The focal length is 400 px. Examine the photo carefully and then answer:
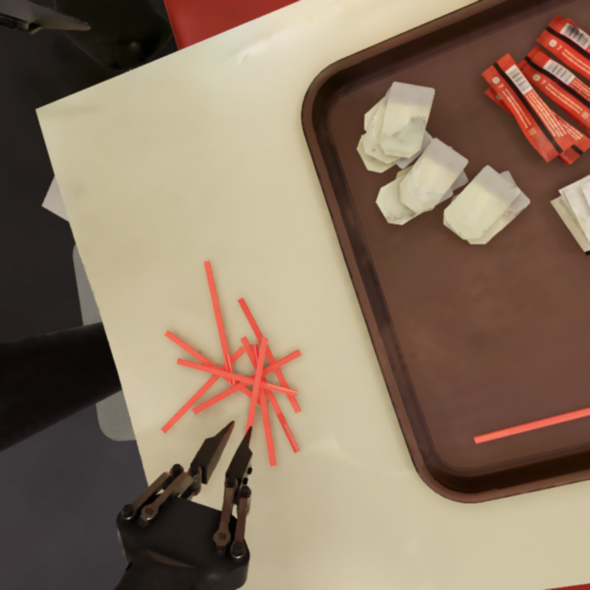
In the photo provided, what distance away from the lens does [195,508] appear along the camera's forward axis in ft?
0.921

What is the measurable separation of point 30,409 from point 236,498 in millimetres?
326

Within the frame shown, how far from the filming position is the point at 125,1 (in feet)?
3.659

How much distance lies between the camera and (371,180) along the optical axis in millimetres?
380

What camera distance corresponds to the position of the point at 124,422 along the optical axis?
108.2 centimetres

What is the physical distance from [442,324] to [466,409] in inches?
3.30

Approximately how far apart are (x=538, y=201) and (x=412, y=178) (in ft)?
0.372

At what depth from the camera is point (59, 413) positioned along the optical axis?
0.539 metres

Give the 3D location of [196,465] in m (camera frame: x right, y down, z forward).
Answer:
(-0.075, 0.130, 0.307)

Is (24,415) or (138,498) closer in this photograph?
(138,498)

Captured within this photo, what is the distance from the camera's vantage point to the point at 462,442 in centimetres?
38.3

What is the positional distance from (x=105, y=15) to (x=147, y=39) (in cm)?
11.5

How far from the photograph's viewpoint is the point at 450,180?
353 millimetres

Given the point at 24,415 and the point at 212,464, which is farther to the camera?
the point at 24,415

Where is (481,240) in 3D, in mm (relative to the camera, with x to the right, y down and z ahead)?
(166, -48, 359)

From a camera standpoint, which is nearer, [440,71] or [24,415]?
[440,71]

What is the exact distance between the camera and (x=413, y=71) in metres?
0.368
